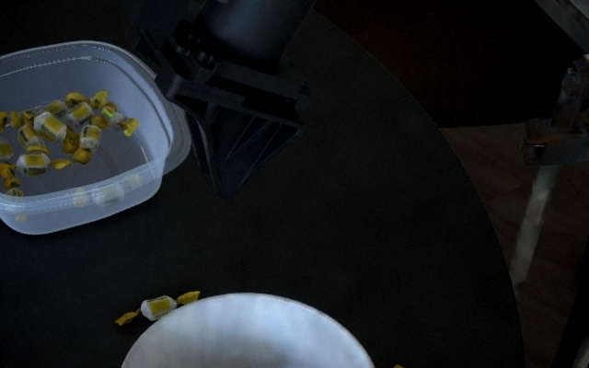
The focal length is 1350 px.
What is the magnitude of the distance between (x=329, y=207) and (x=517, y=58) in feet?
2.280

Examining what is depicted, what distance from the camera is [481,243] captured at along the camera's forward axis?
1.026m

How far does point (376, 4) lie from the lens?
1.720m

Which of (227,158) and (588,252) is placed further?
(588,252)

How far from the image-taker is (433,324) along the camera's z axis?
96.4 centimetres

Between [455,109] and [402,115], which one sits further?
[455,109]

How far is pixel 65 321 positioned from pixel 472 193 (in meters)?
0.337

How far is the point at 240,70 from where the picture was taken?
779 mm

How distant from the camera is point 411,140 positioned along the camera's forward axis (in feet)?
3.623

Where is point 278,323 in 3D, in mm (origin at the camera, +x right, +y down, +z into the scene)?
(-10, 90, 873)

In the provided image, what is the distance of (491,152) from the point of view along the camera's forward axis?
7.292 ft

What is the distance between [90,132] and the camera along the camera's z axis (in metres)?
1.061

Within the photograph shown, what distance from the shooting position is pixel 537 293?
2.002m

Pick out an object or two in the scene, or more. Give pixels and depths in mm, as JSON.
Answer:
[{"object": "sweet", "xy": [160, 307], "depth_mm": 940}]

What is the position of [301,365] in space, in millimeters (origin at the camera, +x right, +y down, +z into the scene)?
(5, 119, 880)

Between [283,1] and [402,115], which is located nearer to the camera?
[283,1]

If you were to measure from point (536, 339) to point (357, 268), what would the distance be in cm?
100.0

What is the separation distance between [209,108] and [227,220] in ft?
0.787
